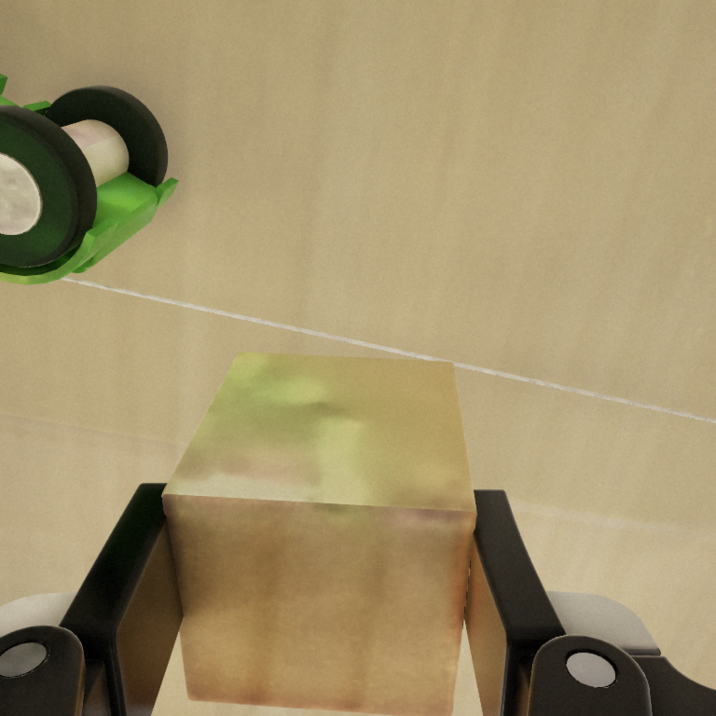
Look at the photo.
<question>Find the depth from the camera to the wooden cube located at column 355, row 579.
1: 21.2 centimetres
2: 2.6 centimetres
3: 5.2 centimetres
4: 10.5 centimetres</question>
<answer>4</answer>
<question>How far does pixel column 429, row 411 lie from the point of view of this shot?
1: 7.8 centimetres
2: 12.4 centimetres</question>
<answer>2</answer>
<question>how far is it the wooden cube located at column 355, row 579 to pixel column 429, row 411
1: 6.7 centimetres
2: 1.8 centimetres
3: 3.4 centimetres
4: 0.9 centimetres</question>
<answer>3</answer>
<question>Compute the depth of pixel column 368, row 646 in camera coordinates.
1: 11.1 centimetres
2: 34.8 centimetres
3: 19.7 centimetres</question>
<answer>1</answer>
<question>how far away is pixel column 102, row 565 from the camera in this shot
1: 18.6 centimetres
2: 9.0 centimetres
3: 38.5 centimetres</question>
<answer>2</answer>
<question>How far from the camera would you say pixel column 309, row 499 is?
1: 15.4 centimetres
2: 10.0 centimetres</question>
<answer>2</answer>
